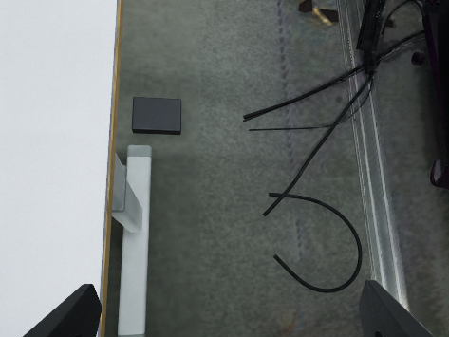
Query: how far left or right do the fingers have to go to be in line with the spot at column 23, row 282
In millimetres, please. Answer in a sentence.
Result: The lateral move that lines the hand up with the spot at column 23, row 282 is 134mm to the left.
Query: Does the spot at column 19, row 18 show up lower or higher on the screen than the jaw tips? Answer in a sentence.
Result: In the camera image, the spot at column 19, row 18 appears higher than the jaw tips.
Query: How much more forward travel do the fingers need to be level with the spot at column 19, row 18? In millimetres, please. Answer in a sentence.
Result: To be level with the spot at column 19, row 18, the gripper must still advance 214mm.
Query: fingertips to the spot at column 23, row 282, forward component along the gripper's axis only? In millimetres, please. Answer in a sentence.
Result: The gripper's remaining advance to be level with the spot at column 23, row 282 is 69mm.
